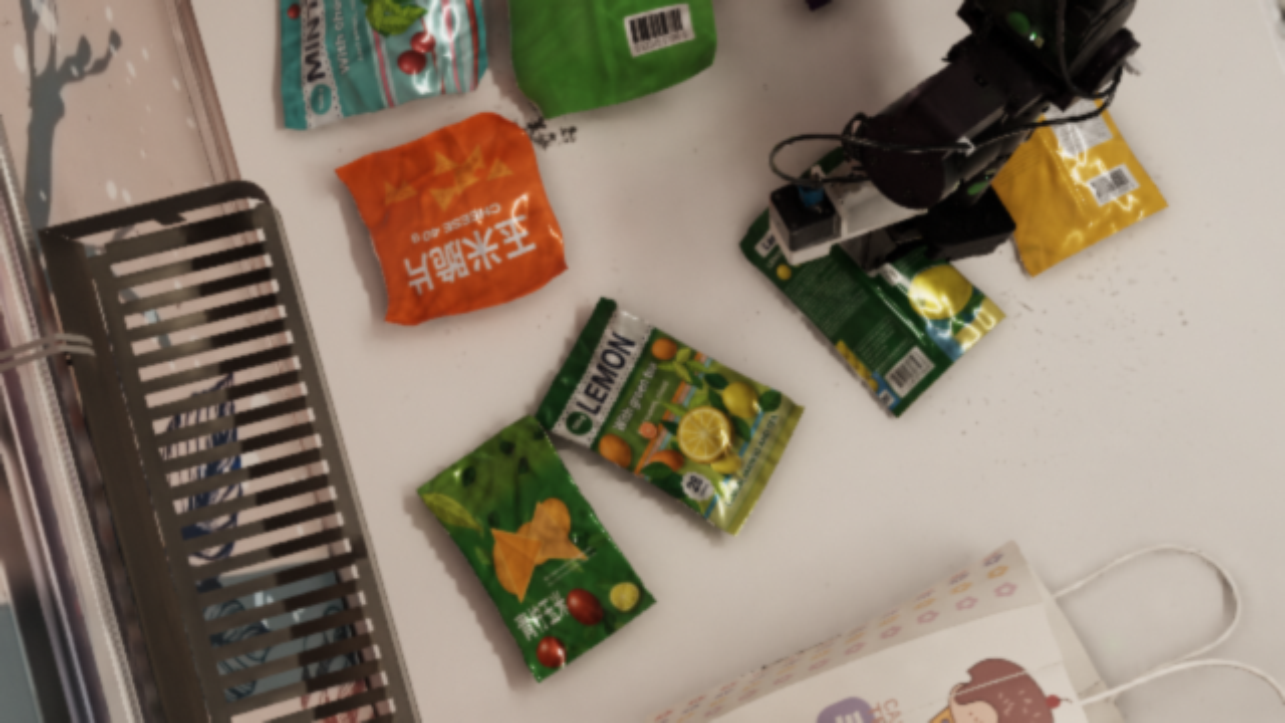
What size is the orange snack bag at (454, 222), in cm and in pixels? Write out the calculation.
Real size: about 12.4 cm
Opposite edges: (425, 134), (483, 309)
Size in pixels = sqrt((483 - 425)^2 + (309 - 134)^2) = 184 px
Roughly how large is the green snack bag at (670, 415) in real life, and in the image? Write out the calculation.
Real size: about 15.8 cm
Opposite edges: (568, 357), (772, 473)
Size in pixels = sqrt((772 - 568)^2 + (473 - 357)^2) = 235 px
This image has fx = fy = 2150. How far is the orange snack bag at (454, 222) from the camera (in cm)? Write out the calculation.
Distance from the camera = focal length * real size / size in pixels = 2150 * 12.4 / 184 = 144.9 cm
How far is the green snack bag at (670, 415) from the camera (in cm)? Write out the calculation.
Distance from the camera = focal length * real size / size in pixels = 2150 * 15.8 / 235 = 144.6 cm
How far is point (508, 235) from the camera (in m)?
1.44
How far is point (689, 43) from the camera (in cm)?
141.2
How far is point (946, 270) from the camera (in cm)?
140.2
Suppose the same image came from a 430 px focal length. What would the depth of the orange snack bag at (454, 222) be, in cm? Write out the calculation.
Distance from the camera = focal length * real size / size in pixels = 430 * 12.4 / 184 = 29.0 cm
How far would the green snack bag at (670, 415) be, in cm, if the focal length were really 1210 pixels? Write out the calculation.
Distance from the camera = focal length * real size / size in pixels = 1210 * 15.8 / 235 = 81.4 cm
